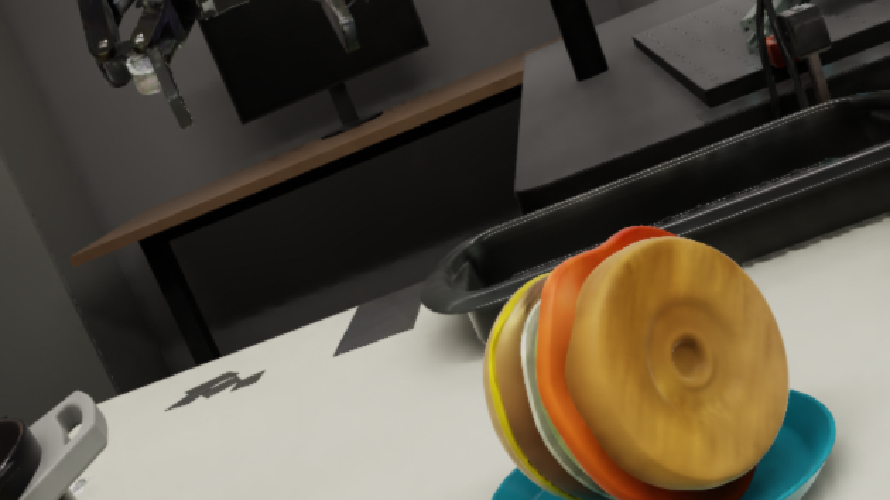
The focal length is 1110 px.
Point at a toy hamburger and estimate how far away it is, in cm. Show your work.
Position in the image: (667, 362)
Edges: (484, 354), (789, 381)
Size in pixels = √((789 - 484)² + (381 - 354)²) = 306 px
Physical size ≈ 8.0 cm
Depth = focal length × physical size / size in pixels = 1110 × 8.0 / 306 = 29.0 cm
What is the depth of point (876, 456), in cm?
29.2
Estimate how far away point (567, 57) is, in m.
1.512
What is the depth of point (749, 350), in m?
0.290
